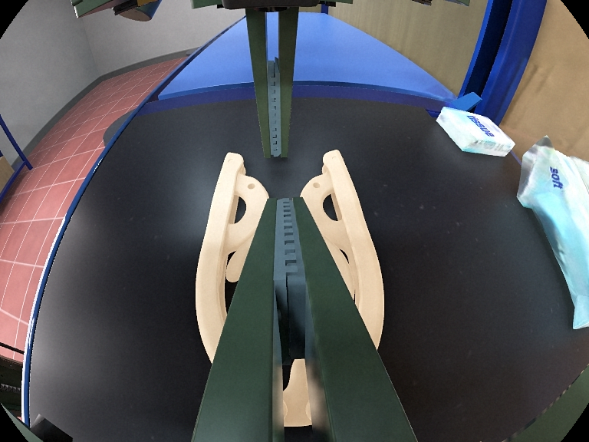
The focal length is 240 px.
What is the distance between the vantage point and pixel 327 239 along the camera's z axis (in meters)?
0.098

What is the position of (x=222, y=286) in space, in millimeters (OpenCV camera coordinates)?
(-29, 26, 90)

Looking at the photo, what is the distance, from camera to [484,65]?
17.2 cm

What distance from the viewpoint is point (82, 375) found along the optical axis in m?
0.061

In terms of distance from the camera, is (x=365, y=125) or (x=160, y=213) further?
(x=365, y=125)

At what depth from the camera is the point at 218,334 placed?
0.234 feet

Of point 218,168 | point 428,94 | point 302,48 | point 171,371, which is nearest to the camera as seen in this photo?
point 171,371

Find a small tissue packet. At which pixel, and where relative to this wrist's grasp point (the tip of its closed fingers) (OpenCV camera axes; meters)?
[497, 143], offset (0.171, -0.067, 0.056)

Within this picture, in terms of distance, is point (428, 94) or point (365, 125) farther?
point (428, 94)

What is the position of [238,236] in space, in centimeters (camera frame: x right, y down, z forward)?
(-2.4, 0.7, 9.8)

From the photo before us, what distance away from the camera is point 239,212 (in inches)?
4.56

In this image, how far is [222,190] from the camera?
110mm

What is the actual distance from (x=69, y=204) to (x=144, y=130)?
5.391 feet

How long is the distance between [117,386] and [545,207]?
26.1 centimetres

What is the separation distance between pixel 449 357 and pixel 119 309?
145mm

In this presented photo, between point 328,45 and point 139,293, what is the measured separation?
445mm

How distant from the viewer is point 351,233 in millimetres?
97

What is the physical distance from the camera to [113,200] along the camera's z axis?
4.75 inches
